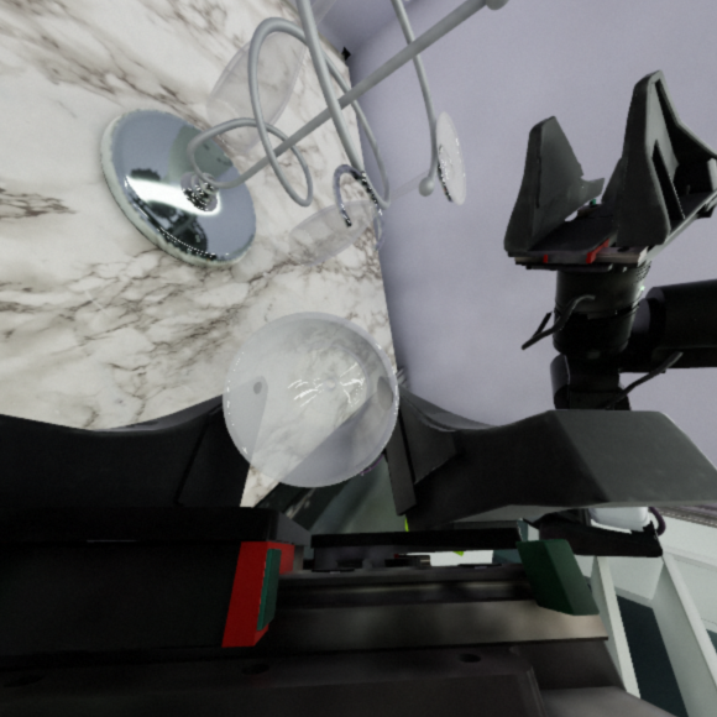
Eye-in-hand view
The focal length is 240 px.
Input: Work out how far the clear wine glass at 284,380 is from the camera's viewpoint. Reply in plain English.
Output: I'd say 14.5 cm.
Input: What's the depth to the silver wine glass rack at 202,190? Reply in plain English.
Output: Close to 26.4 cm.
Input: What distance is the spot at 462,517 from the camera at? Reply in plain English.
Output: It's 6.3 cm away.
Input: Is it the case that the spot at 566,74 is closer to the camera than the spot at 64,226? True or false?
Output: false
